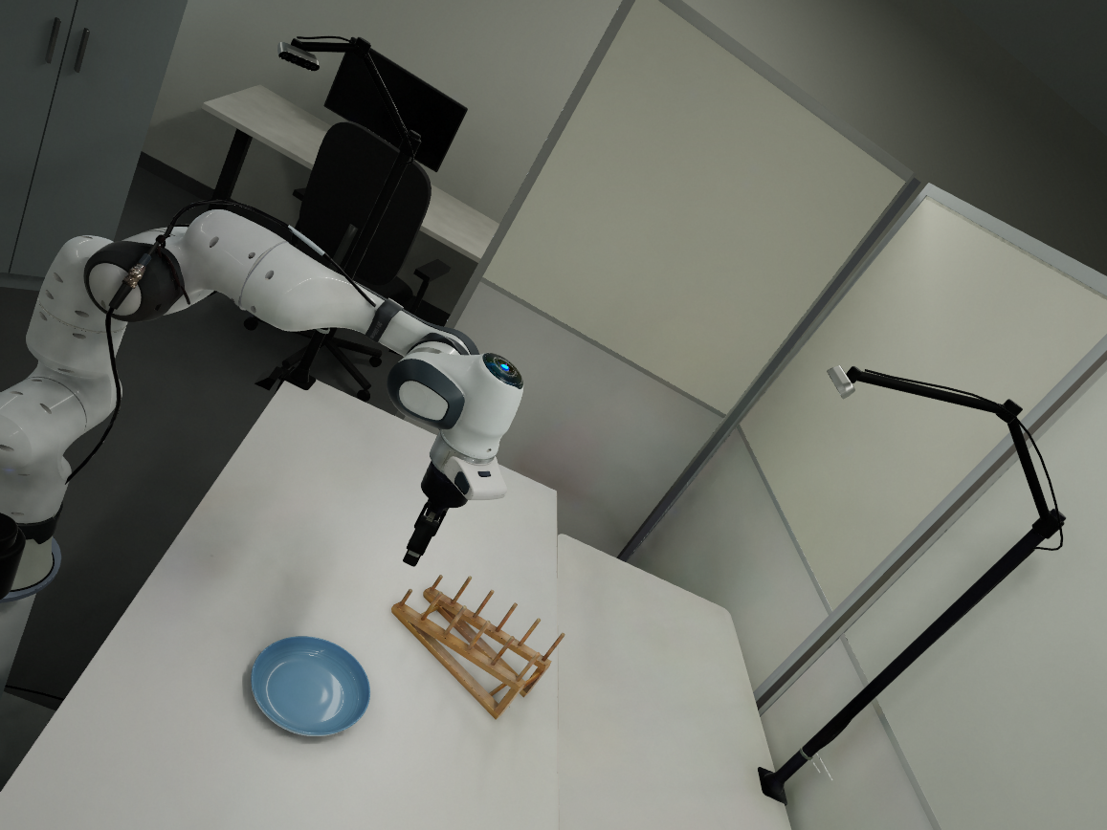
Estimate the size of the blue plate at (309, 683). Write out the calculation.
True size: about 19.3 cm
Edges: (251, 686), (370, 686)
Apparent size = 370 - 251 = 119 px
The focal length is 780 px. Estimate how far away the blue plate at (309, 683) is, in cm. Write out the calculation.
Depth = focal length * true size / apparent size = 780 * 19.3 / 119 = 126.5 cm
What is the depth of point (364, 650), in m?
1.459
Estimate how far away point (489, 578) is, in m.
1.831
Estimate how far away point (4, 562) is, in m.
0.457
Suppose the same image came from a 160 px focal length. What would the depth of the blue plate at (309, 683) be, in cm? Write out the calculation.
Depth = focal length * true size / apparent size = 160 * 19.3 / 119 = 25.9 cm
